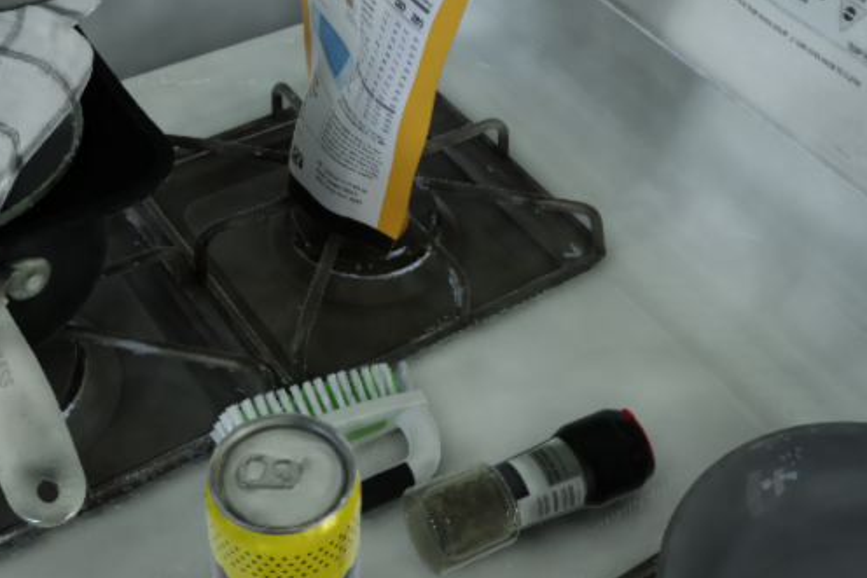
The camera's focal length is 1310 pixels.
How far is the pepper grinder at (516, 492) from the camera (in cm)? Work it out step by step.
Physical size: about 12.3 cm
Endpoints: (410, 538), (647, 436)
Size in pixels = sqrt((647 - 410)^2 + (538 - 436)^2) = 258 px
Depth = focal length * physical size / size in pixels = 1310 * 12.3 / 258 = 62.5 cm
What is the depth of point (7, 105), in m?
0.559
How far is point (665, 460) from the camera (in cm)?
67.2
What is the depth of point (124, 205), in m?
0.593
